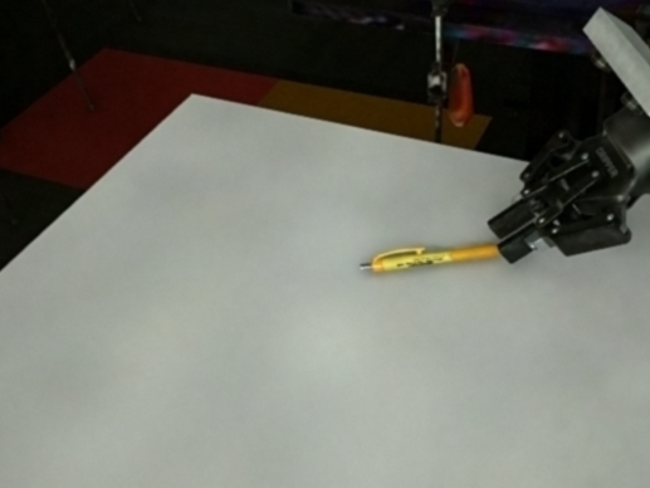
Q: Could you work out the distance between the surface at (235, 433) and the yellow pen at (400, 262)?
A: 21.2 cm
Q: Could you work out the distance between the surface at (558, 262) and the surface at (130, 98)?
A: 189.7 cm
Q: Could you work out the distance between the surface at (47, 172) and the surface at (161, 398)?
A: 165.9 cm
